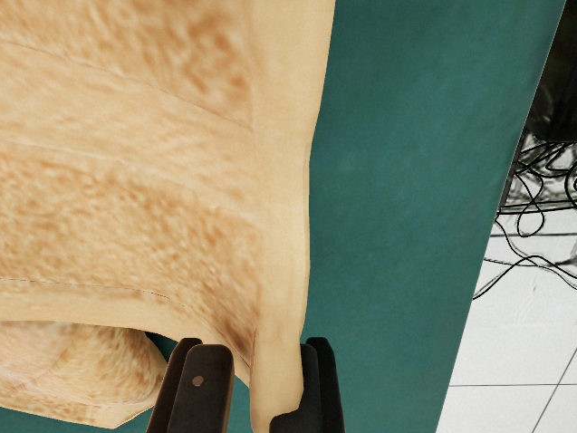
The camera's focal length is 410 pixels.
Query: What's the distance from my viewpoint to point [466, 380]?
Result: It's about 135.9 centimetres away.
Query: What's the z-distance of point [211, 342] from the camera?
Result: Roughly 10.9 centimetres.
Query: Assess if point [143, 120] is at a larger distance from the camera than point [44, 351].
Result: no
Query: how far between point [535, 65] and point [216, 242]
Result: 11.2 centimetres or so.
